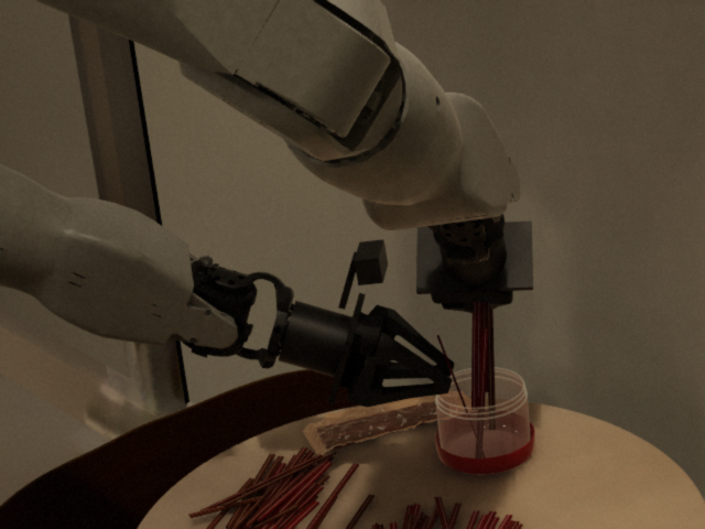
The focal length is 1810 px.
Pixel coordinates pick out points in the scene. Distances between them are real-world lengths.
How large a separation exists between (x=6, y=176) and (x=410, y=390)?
0.40 m

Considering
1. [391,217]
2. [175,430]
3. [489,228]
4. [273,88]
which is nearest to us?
[273,88]

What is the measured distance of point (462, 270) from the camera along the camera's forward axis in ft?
5.12

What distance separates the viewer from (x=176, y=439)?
1963 millimetres

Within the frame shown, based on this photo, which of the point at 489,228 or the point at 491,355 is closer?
the point at 489,228

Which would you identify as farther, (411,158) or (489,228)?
(489,228)

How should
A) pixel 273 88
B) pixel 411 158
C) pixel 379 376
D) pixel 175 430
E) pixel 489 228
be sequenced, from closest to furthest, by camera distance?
pixel 273 88 < pixel 411 158 < pixel 489 228 < pixel 379 376 < pixel 175 430

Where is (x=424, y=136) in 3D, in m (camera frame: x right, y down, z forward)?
(0.048, -0.086, 1.206)

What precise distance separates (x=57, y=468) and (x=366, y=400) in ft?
1.36

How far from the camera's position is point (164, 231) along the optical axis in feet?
5.34

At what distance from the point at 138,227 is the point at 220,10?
62.2cm

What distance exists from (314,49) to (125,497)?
1.00 m

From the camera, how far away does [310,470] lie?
1653mm

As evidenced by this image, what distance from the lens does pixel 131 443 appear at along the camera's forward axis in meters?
1.93

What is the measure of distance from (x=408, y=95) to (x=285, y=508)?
53.6 centimetres

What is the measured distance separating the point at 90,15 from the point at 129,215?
2.042 feet

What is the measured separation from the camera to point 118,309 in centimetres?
157.3

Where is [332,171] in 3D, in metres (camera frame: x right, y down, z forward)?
(-0.013, -0.061, 1.193)

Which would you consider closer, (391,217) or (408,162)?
(408,162)

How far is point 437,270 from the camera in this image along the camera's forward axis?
5.225ft

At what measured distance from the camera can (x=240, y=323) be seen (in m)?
1.63

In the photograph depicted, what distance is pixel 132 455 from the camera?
6.342 ft

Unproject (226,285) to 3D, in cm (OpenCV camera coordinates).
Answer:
(-11.2, 1.9, 161.0)
